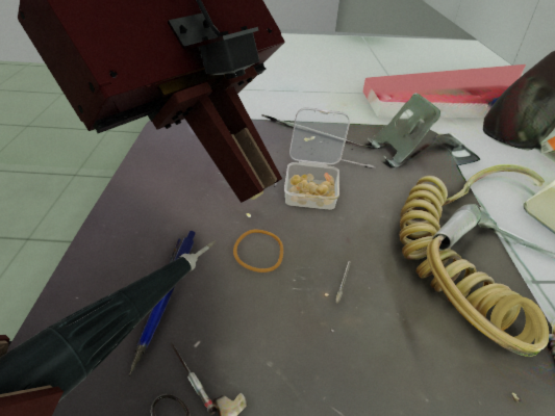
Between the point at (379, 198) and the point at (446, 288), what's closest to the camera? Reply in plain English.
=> The point at (446, 288), by the look of it.
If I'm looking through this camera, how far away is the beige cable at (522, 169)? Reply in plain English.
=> Roughly 472 mm.
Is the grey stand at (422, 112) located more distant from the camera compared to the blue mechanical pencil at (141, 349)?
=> Yep
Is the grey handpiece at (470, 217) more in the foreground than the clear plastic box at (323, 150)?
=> Yep
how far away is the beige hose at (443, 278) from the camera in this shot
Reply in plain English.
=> It's about 281 mm away.
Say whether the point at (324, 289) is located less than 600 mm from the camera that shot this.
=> Yep
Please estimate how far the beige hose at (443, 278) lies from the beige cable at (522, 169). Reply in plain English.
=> I get 266 mm.
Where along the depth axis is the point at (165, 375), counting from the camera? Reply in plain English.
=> Around 275 mm.
